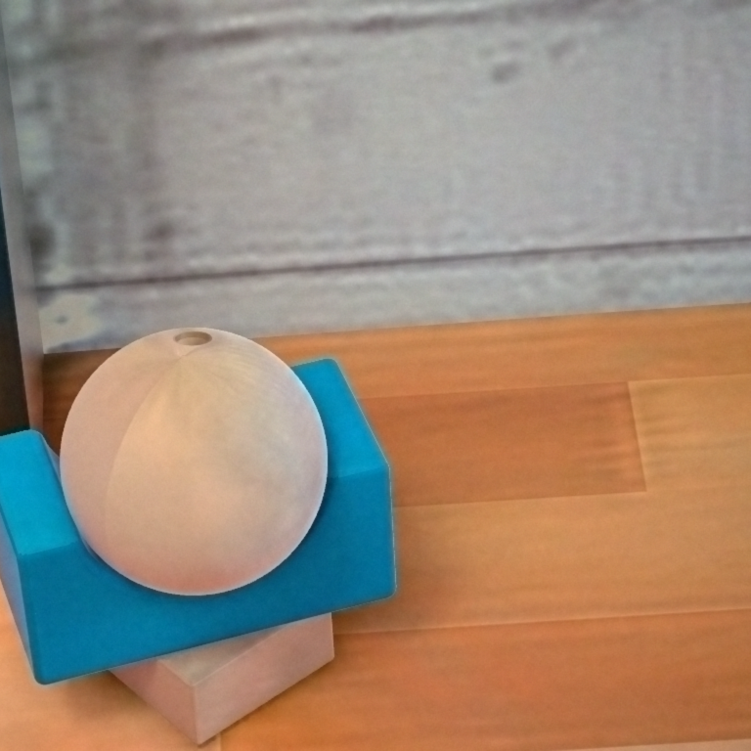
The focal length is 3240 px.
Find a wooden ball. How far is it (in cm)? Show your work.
Position in the image: (194, 508)
Endpoints: (98, 366), (288, 556)
Span in the image = √((288 − 98)² + (556 − 366)²) = 269 px
Actual span ≈ 4.1 cm
Depth = focal length × actual span / span in the image = 3240 × 4.1 / 269 = 49.4 cm
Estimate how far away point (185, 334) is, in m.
0.496
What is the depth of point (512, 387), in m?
0.586
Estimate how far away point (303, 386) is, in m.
0.499
